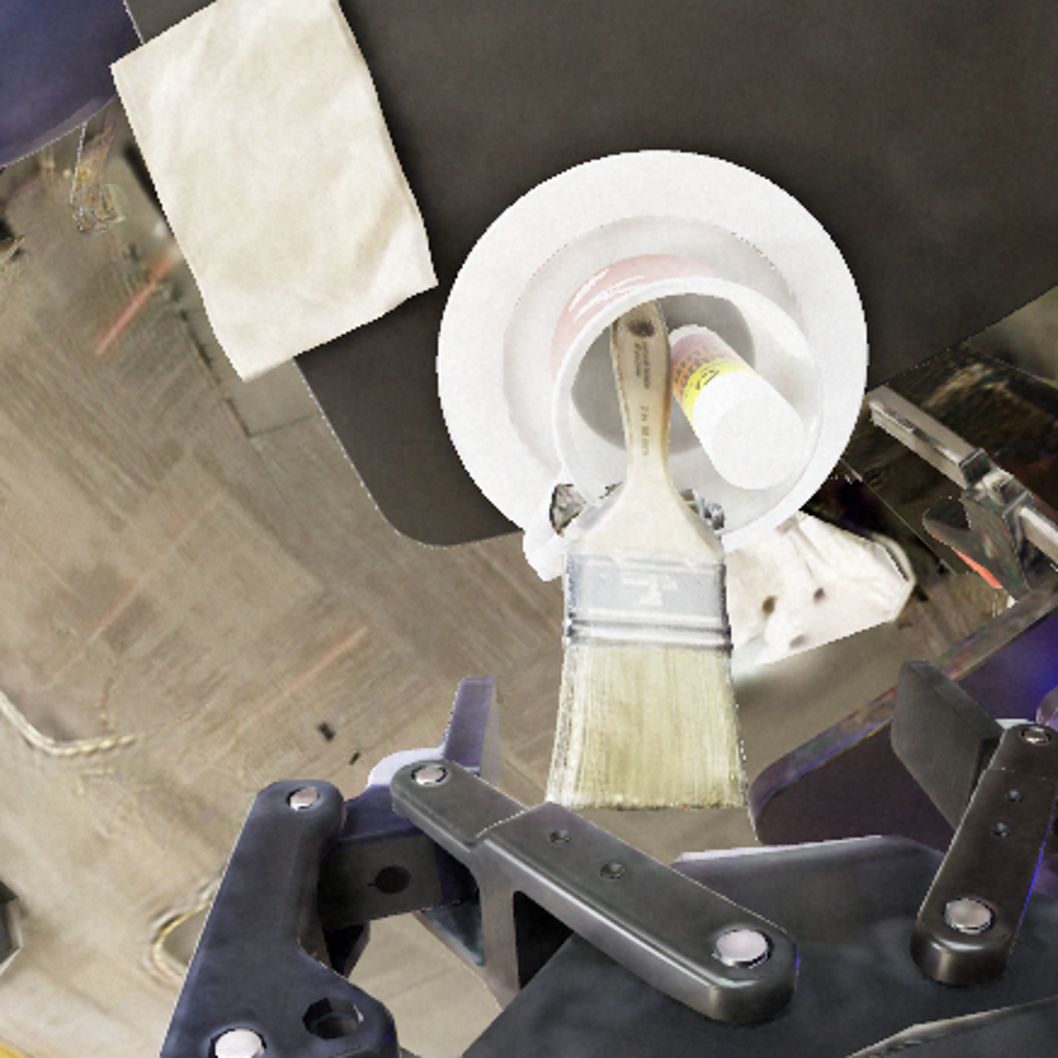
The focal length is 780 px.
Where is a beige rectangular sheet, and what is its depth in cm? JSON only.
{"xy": [323, 170], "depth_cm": 28.3}
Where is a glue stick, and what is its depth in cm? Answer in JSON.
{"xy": [700, 354], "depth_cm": 27.8}
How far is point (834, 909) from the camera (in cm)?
8.4
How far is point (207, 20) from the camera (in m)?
0.24
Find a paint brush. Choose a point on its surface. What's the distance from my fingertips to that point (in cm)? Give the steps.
Where the fingertips would meet: at (694, 689), depth ~ 17.3 cm
Paint brush: at (621, 604), depth ~ 25.1 cm
Forward = object depth - fingertip depth = 25.1 - 17.3 = 7.8 cm
Right of the fingertips ~ -1.5 cm
Down from the fingertips ~ -1.6 cm
Total distance = sqrt(forward**2 + right**2 + down**2) = sqrt(7.8**2 + (-1.5)**2 + (-1.6)**2) = 8.1 cm
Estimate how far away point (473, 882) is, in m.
0.12
